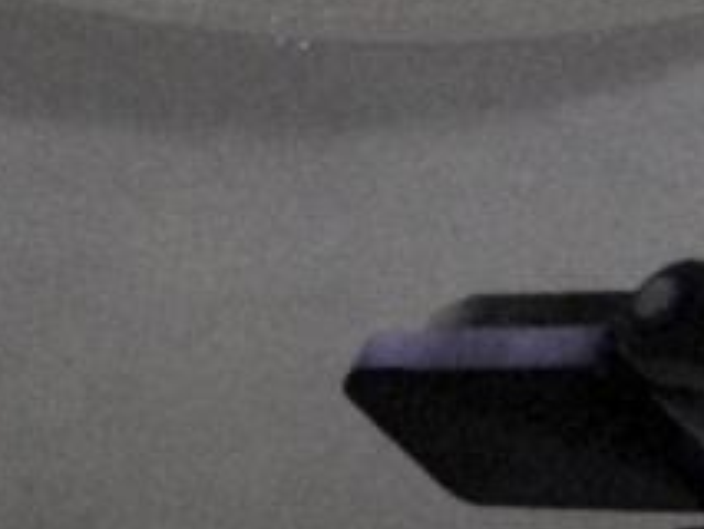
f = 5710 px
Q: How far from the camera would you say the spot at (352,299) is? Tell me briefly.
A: Depth: 74.8 centimeters.
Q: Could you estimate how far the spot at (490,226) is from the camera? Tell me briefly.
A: That's 76.5 centimeters.
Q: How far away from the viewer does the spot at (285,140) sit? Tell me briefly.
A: Maybe 77.6 centimeters.
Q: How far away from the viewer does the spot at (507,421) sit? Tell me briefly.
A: It's 55.3 centimeters away.
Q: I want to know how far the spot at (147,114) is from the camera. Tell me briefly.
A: The spot at (147,114) sits about 77.7 centimeters away.
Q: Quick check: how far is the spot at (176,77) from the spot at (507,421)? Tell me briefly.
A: Looks like 23.8 centimeters.
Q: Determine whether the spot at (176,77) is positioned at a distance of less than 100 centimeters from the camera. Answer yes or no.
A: Yes.
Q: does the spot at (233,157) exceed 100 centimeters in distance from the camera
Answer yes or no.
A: No.
